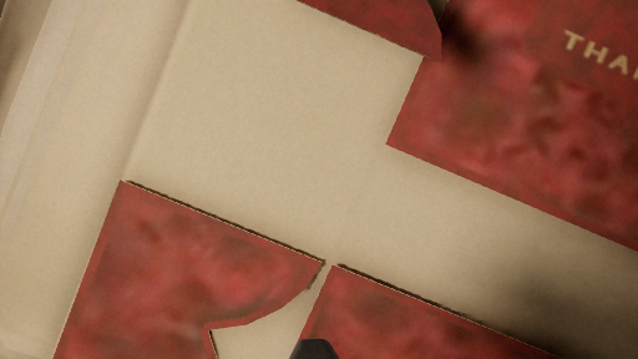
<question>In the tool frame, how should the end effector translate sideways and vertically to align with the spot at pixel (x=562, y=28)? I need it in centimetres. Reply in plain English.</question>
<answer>The alignment correction needed for the spot at pixel (x=562, y=28) in the gripper's own frame is 7.7 cm to the right and 1.5 cm up.</answer>
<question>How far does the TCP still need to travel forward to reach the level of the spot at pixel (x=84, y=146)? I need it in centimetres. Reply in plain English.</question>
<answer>12.7 cm more.</answer>
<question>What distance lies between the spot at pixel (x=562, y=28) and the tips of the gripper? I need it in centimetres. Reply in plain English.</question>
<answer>About 14.8 cm from the spot at pixel (x=562, y=28).</answer>
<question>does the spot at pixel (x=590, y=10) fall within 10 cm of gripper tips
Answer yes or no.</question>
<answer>no</answer>
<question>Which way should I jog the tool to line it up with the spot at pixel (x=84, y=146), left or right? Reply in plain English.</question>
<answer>I'd say left.</answer>
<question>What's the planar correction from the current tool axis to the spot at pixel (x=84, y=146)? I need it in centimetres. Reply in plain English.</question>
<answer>It's 6.8 cm to the left and 2.2 cm down in the gripper's frame.</answer>
